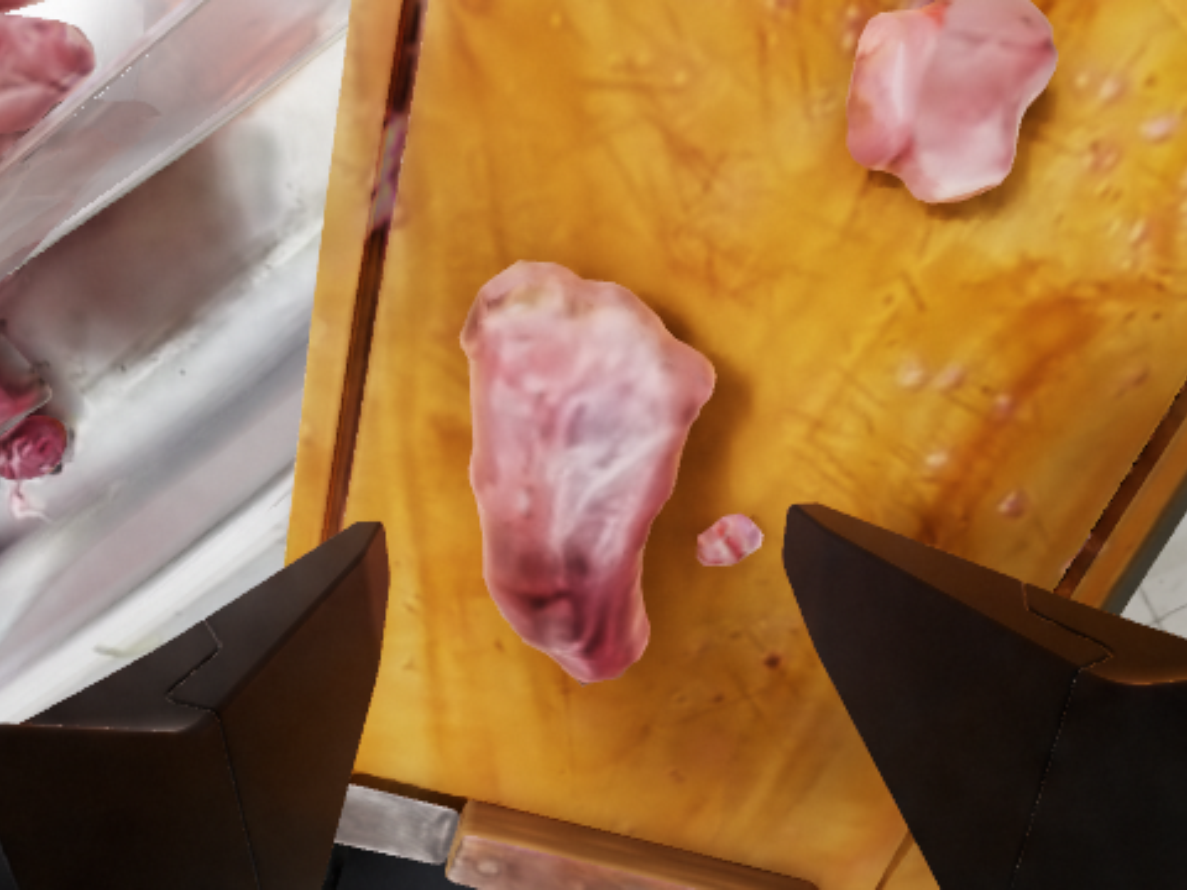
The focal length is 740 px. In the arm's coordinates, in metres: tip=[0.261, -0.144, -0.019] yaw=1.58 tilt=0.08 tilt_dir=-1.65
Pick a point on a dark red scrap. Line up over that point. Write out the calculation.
Dark red scrap: pixel (33, 456)
Where the gripper would land: (584, 505)
Error right in the picture ~ -0.226 m
Error up in the picture ~ -0.057 m, ignoring height (the point only appears above the landing spot because of the viewpoint)
Picture right, in the arm's axes = (cos(yaw), sin(yaw)) = (cos(1.58), sin(1.58)) = (-0.009, 1.000)
Picture up, in the arm's axes = (-sin(yaw), cos(yaw)) = (-1.000, -0.009)
Move = error right * picture right + error up * picture up = -0.226 * (-0.009, 1.000) + (-0.057) * (-1.000, -0.009) = (0.059, -0.225) m
New position = tip + move = (0.261, -0.144) + (0.059, -0.225) = (0.320, -0.369) m
Distance to move = sqrt(0.059**2 + (-0.225)**2) = 0.233 m
Lined up to begin with (within 0.02 m)? 0.233 >= 0.02, so no
